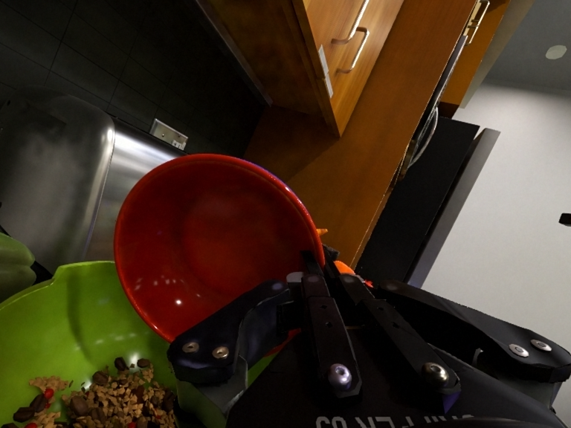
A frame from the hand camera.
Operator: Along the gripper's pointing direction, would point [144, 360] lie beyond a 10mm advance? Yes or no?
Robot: Yes
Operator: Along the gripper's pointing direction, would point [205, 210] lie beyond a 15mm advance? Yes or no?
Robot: Yes
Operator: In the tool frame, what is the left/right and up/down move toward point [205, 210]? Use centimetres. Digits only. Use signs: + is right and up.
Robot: [-7.7, 2.9]
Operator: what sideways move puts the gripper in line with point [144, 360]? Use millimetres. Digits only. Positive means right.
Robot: -133
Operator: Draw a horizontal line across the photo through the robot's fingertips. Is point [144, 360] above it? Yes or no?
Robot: No
